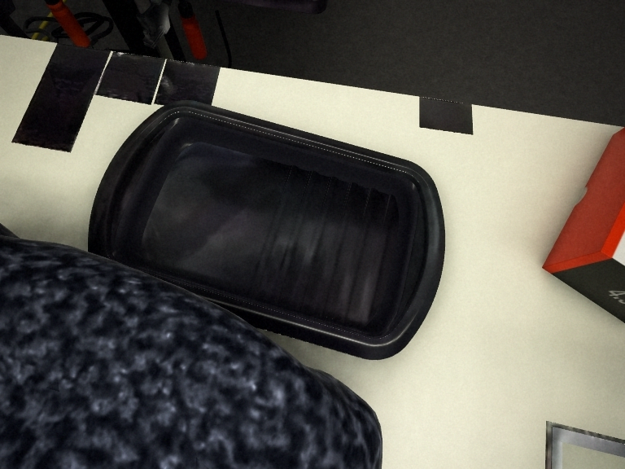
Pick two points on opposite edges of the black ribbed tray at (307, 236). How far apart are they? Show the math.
True size ≈ 25.3 cm
Edge pixels: (102, 176), (441, 275)
Size in pixels = sqrt((441 - 102)^2 + (275 - 176)^2) = 353 px
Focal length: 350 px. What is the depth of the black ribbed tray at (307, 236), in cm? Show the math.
Distance = focal length * true size / size in pixels = 350 * 25.3 / 353 = 25.1 cm
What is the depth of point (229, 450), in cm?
13.1
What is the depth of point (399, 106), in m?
0.32
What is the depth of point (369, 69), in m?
1.28
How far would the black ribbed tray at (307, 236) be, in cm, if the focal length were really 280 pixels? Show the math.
Distance = focal length * true size / size in pixels = 280 * 25.3 / 353 = 20.1 cm
